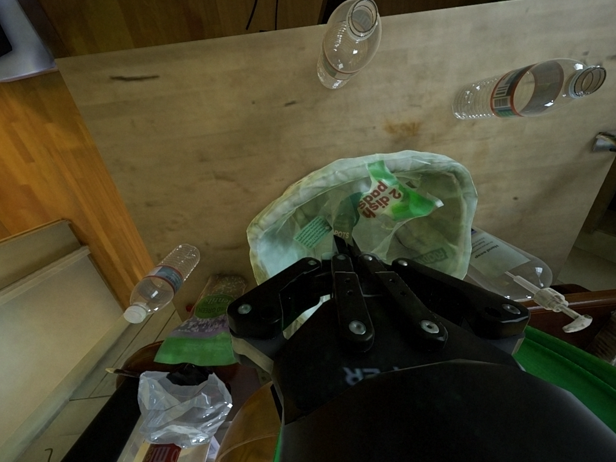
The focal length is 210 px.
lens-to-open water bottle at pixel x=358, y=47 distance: 22.1 centimeters.
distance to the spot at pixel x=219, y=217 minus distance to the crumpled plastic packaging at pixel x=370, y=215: 28.9 centimeters.
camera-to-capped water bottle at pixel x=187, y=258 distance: 44.5 centimeters.
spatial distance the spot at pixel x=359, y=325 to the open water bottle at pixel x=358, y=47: 26.9 centimeters.
